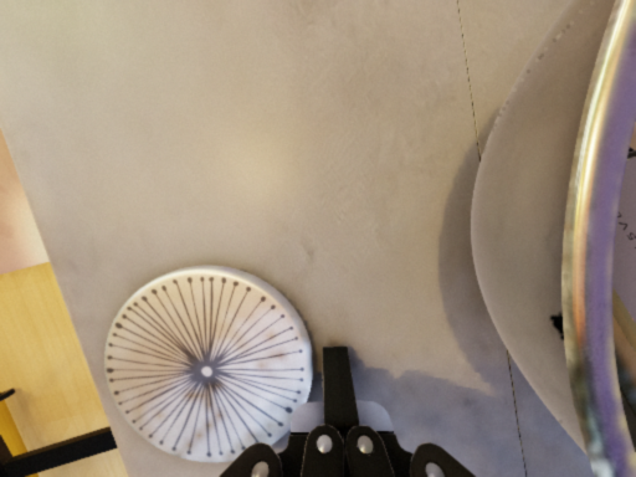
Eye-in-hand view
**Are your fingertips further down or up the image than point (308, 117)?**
Down.

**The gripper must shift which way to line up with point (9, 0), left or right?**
Left.

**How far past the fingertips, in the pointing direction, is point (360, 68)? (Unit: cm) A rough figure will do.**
2 centimeters.

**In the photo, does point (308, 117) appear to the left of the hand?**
Yep.

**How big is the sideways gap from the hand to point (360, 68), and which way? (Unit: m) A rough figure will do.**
Right: 0.01 meters.

